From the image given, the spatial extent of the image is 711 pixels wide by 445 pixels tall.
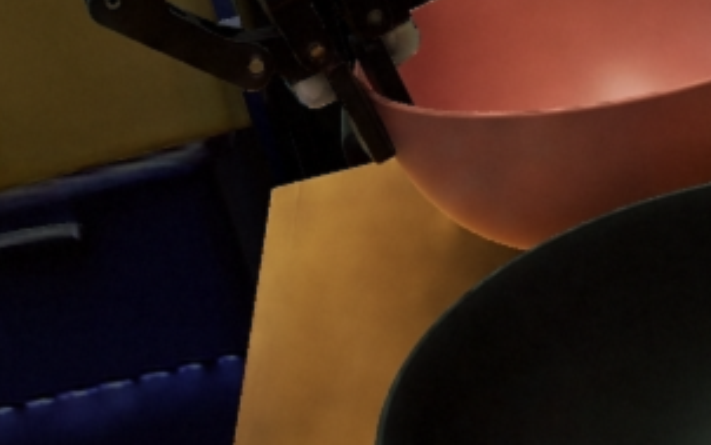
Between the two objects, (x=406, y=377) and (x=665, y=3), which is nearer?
(x=406, y=377)

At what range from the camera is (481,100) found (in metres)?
0.52

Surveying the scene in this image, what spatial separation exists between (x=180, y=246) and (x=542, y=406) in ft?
3.70

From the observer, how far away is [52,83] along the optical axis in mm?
1340

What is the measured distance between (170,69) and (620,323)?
3.367ft

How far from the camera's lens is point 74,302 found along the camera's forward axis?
4.852 feet

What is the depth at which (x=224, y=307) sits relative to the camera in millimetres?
1484

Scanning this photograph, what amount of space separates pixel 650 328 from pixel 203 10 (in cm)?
100.5

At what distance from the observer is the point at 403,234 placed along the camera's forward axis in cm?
52.0

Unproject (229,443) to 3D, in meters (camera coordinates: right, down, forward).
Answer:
(-0.144, 0.252, 1.563)

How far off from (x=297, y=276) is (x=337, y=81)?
11.6 centimetres

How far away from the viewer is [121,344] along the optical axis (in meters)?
1.50

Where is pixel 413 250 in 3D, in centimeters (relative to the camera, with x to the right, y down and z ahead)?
(2.1, 1.0, 50.6)

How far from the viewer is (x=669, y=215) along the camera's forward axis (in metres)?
0.35

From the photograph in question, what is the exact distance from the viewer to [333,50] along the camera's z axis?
41.2 cm

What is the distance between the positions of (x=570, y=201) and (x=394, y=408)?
0.11 meters

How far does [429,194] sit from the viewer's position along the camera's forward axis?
0.43m

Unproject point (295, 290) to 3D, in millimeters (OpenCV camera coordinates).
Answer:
(-22, 25, 504)

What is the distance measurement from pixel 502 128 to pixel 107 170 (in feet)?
3.48

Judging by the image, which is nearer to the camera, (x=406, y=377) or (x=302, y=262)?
(x=406, y=377)
